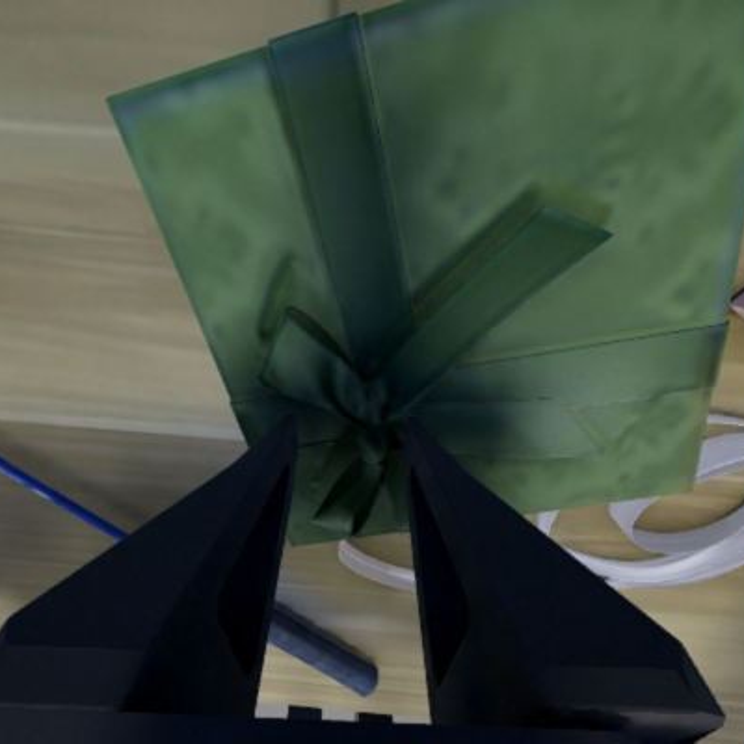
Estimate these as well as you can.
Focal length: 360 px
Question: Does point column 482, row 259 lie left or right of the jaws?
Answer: right

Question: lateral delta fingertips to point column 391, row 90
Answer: right by 0.009 meters

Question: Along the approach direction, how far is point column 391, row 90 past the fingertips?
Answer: 0.023 meters

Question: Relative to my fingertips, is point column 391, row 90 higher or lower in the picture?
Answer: higher

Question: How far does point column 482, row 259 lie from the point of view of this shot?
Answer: 0.098 meters

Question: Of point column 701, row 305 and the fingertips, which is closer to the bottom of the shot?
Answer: the fingertips

